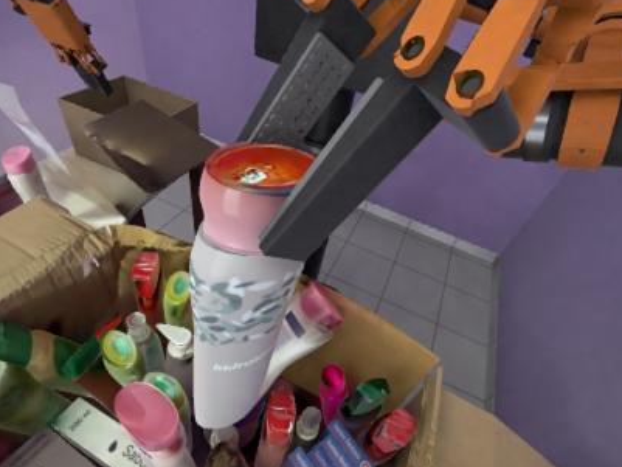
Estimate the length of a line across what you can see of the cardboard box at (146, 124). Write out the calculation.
Actual span ≈ 30.3 cm
Edges: (83, 157), (196, 100)
Span in pixels = √((196 - 83)² + (157 - 100)²) = 127 px
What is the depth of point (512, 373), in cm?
157.4
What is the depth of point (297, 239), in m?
0.117
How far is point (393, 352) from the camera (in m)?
0.400
